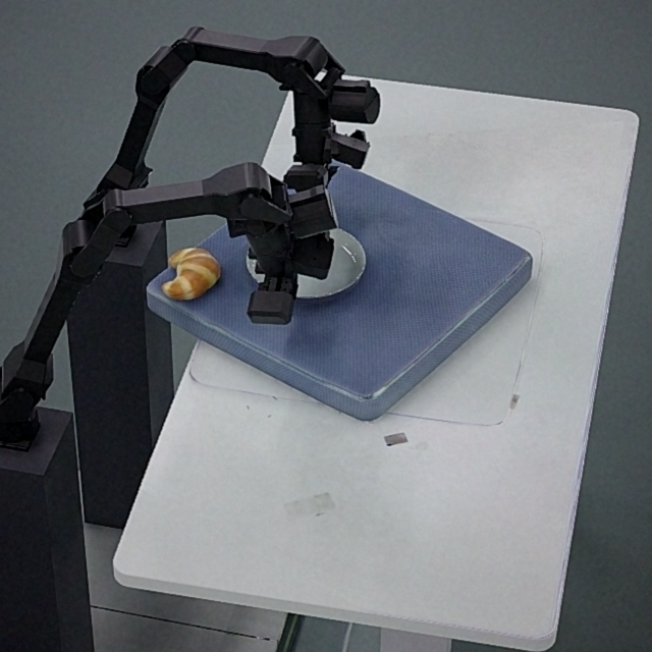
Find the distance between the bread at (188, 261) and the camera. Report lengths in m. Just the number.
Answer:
3.29
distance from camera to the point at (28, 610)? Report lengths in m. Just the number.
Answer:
3.44
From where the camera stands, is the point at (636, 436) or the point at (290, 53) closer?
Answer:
point at (290, 53)
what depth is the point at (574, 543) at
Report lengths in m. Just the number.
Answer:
4.08
